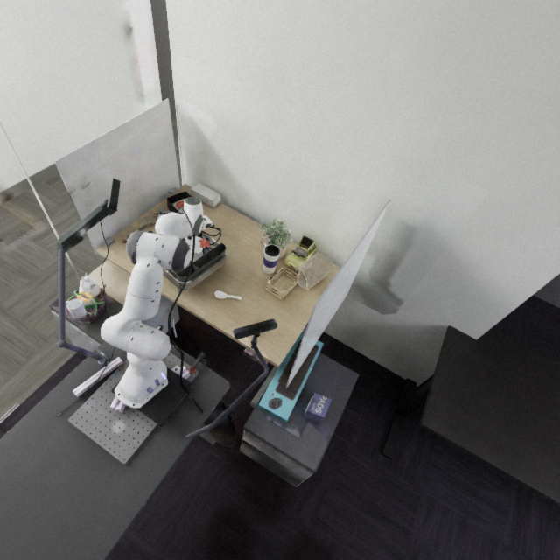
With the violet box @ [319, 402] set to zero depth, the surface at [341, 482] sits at 40 cm.
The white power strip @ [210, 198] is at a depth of 223 cm.
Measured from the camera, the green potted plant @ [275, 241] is 196 cm away.
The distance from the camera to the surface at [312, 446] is 170 cm.
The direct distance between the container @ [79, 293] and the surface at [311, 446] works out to 139 cm.
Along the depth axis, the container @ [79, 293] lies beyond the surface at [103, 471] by 47 cm.
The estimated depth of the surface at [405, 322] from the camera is 220 cm.
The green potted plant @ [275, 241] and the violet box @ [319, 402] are 86 cm apart.
